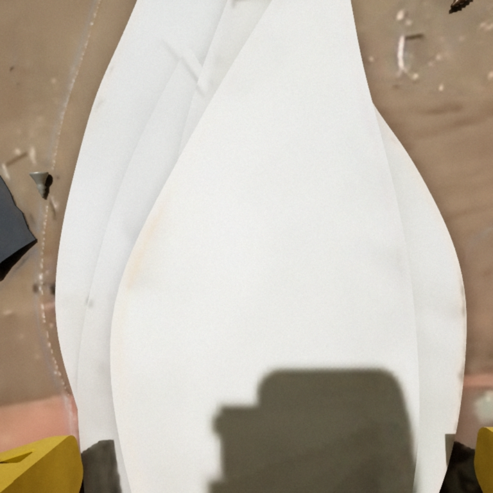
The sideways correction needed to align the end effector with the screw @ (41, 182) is 0.080 m left.
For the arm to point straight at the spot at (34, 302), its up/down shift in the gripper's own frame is 0.016 m up.
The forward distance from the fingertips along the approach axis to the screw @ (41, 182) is 0.053 m.
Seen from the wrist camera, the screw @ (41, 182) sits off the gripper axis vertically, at 0.057 m up.
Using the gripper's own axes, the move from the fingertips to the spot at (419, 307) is 0.045 m right, 0.023 m up and 0.029 m forward.
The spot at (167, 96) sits 0.106 m from the gripper's fingertips.
